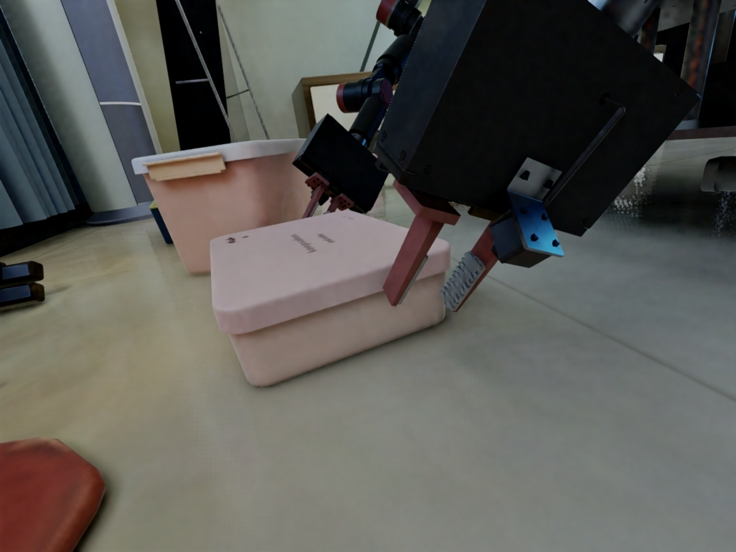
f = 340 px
1. Need depth of the point at (45, 87) from the camera.
1137mm
2. What's the depth of the point at (277, 125) in this frame?
1770mm
3. What's the depth to the pink box lid at (301, 263)?
294mm
4. quick q: the point at (668, 399) farther from cam than the point at (278, 18)?
no
